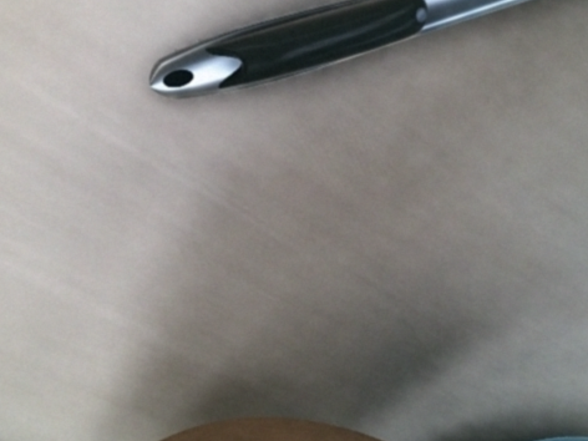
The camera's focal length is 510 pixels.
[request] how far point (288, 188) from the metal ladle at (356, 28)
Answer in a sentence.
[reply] Point (288, 188) and the metal ladle at (356, 28) sit about 7.0cm from each other.
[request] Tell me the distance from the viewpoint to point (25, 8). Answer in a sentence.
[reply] The camera is separated from point (25, 8) by 16.7cm.
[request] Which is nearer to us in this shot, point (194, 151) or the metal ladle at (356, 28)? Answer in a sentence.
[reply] Comparing how far point (194, 151) and the metal ladle at (356, 28) are from the camera, the nearer is the metal ladle at (356, 28).
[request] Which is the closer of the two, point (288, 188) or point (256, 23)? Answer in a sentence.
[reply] Of point (256, 23) and point (288, 188), the one nearer the lens is point (256, 23).
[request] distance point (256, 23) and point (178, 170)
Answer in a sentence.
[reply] Taking depth into account, point (256, 23) and point (178, 170) are 6.4cm apart.
